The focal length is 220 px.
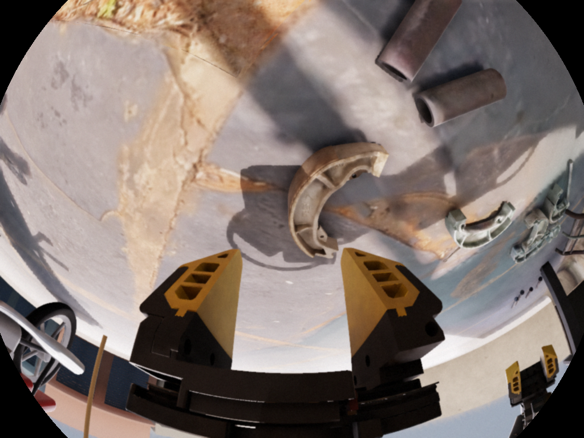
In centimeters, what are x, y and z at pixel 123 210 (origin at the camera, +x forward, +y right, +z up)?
(20.3, -20.1, 1.1)

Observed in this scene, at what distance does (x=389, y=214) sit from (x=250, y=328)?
409 millimetres

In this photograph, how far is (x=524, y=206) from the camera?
0.197 metres

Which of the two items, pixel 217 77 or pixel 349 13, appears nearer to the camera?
pixel 349 13

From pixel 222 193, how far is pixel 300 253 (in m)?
0.115

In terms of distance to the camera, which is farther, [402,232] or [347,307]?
[402,232]

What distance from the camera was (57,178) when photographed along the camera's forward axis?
161 mm

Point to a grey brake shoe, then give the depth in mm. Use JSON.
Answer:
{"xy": [458, 231], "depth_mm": 205}

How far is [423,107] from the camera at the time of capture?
0.422 feet

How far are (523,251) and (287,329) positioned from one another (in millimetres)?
561

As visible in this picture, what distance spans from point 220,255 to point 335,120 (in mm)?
121

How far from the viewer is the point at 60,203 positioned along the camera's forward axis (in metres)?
0.190

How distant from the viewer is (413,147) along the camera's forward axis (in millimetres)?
157

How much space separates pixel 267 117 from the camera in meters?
0.145

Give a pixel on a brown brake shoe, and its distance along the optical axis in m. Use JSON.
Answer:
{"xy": [310, 196], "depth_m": 0.176}

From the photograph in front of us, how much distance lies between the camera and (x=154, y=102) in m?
0.128

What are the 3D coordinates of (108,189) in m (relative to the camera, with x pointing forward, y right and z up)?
(0.181, -0.207, 0.034)

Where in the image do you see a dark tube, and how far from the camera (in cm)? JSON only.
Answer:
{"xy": [403, 52], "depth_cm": 8.8}

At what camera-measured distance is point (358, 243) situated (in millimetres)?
240

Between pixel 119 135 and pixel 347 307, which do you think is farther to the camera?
pixel 119 135
